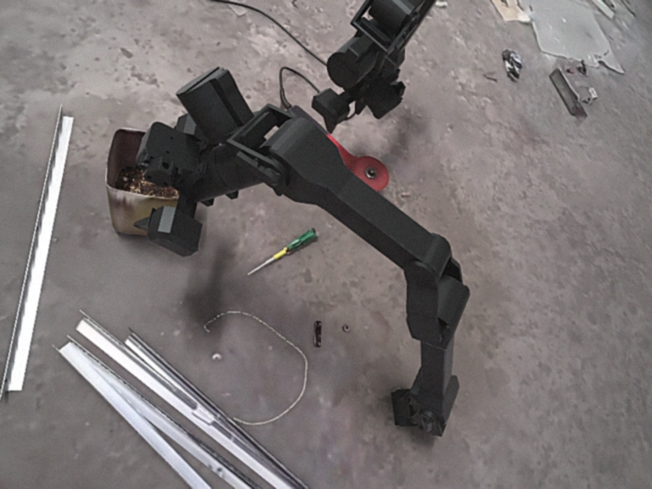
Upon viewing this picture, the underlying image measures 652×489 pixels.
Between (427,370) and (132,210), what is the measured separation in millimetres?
506

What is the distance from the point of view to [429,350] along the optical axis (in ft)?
1.801

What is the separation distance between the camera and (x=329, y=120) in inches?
28.76

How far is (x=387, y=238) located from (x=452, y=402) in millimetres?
386

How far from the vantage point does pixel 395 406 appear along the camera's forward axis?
0.773 m

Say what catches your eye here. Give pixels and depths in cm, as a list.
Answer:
- silver metal angle strip (23, 326): 61.4 cm
- green yellow screwdriver (298, 242): 82.4 cm
- long angle strip (136, 367): 64.7 cm

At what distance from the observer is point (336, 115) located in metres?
0.718

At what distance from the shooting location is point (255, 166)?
41.1 centimetres

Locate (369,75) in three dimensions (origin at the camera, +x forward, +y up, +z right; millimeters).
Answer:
(709, 291, 75)

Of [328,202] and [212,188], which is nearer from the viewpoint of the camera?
[328,202]

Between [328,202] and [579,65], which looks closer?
[328,202]

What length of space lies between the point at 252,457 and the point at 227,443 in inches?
1.83

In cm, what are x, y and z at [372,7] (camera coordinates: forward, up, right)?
(61.8, 35.6, 6.9)

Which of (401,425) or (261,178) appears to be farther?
(401,425)

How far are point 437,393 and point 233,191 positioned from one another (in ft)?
1.406

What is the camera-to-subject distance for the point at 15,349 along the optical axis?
0.600 metres

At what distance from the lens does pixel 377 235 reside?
0.431 meters

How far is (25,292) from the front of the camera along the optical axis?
62.8cm
